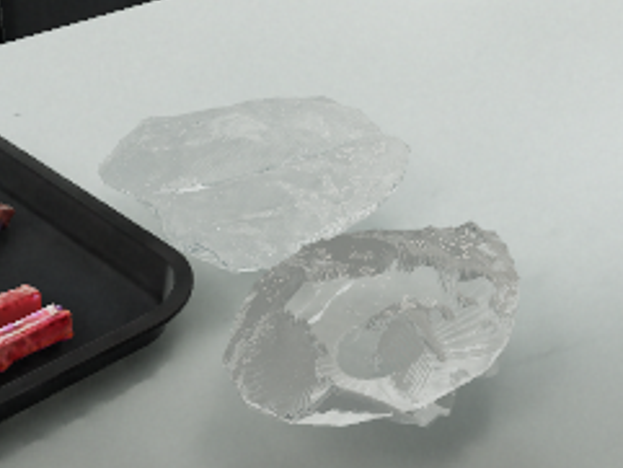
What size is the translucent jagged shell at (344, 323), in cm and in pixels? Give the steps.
Real size: about 13.9 cm
Edge pixels: (233, 323), (513, 323)
Size in the image = 513 - 233 = 280 px
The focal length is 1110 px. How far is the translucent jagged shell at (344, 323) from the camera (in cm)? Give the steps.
Depth = focal length * real size / size in the image = 1110 * 13.9 / 280 = 55.1 cm
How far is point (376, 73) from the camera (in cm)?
87.5
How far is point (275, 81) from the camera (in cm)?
85.8
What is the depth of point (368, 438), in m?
0.540
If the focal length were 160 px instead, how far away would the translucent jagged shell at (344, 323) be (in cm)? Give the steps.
Depth = focal length * real size / size in the image = 160 * 13.9 / 280 = 7.9 cm
